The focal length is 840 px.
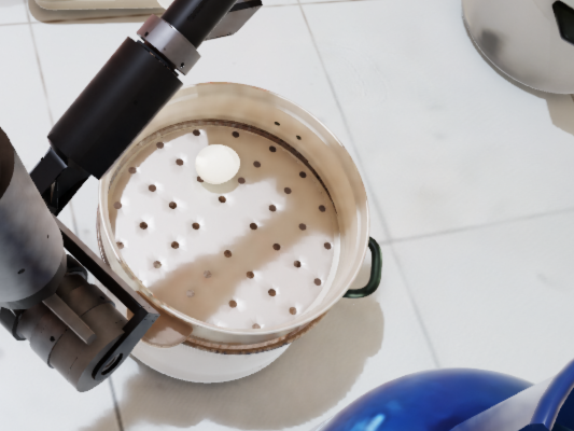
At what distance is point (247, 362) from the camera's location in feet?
2.939

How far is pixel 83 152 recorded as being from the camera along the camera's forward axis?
1.923 ft

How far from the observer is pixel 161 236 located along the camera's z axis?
87.7 cm

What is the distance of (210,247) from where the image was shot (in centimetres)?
88.9

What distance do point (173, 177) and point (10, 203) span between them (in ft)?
1.631

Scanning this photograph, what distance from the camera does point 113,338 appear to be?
0.558 meters

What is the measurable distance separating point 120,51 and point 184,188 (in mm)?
327

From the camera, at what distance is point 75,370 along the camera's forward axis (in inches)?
21.86

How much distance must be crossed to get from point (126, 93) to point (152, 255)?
309 millimetres

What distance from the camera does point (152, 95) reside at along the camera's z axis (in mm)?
593

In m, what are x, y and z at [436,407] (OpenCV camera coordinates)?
(0.103, 0.133, 0.581)

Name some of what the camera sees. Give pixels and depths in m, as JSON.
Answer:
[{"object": "perforated steamer basket", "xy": [248, 199], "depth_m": 0.927}]

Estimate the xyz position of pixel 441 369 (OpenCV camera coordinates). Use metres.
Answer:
(0.117, 0.117, 0.641)

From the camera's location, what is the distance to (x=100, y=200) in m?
0.801
